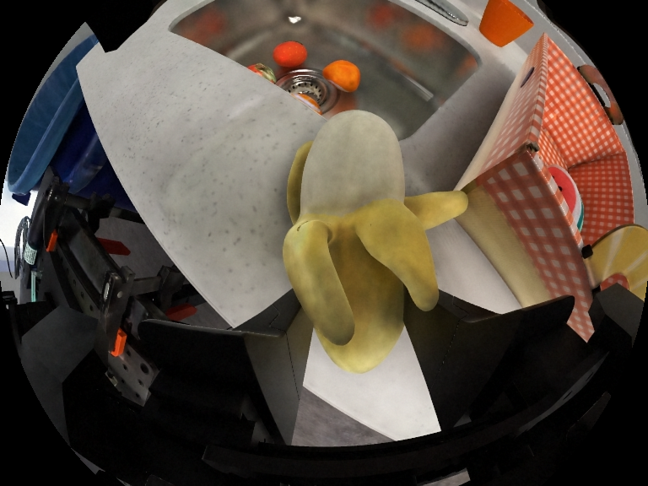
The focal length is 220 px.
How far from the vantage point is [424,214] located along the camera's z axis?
0.113m

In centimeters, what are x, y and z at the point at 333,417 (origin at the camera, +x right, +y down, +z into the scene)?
(5.1, 92.5, 94.2)

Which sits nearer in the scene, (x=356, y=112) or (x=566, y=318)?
(x=566, y=318)

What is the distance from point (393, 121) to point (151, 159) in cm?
32.9

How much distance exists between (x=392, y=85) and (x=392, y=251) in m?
0.387

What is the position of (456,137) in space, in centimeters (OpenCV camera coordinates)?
(11.2, -8.9, 15.2)

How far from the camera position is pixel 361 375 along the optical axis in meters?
0.133

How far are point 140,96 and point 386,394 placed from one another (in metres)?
0.350

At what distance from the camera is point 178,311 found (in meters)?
0.281

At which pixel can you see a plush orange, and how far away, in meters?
(337, 70), 0.255 meters

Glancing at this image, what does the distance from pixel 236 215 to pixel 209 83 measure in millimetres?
130

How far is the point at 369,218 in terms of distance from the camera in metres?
0.079

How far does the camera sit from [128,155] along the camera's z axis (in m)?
0.135

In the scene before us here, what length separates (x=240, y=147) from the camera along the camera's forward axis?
14.1 centimetres

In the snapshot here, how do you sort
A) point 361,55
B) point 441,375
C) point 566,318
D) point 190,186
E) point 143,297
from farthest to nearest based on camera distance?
point 361,55 > point 143,297 > point 190,186 > point 441,375 > point 566,318

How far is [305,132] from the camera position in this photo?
0.472ft

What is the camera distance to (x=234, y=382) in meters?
0.038

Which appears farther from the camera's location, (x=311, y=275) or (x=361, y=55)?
(x=361, y=55)
